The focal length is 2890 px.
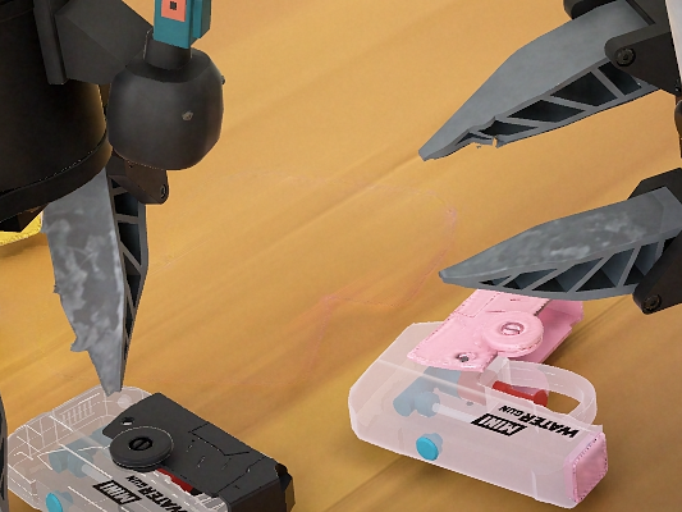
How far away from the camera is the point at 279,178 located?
3.808ft

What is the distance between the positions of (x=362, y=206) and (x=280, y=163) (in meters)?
0.052

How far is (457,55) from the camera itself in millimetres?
1247

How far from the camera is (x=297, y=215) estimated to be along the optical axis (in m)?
1.133

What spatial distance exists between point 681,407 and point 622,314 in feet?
0.215

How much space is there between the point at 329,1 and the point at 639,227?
440 millimetres

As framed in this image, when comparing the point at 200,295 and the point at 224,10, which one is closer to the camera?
the point at 200,295

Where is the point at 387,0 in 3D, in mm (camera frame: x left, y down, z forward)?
(-21, -115, 1300)

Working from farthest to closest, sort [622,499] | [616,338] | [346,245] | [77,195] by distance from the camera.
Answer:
[346,245] > [616,338] > [622,499] > [77,195]

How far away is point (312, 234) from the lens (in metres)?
1.119

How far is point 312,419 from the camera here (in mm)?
1006

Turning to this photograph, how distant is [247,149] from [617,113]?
6.01 inches

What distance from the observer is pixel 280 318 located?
106.7 centimetres

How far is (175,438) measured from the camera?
37.54 inches

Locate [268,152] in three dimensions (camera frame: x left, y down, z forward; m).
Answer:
(0.030, -0.042, 1.181)

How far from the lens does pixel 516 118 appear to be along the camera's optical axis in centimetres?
84.4

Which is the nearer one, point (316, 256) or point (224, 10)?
point (316, 256)

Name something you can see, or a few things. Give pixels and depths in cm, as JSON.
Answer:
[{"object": "pink water gun", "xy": [448, 406], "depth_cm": 96.6}, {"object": "black toy", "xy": [251, 480], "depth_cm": 92.9}]
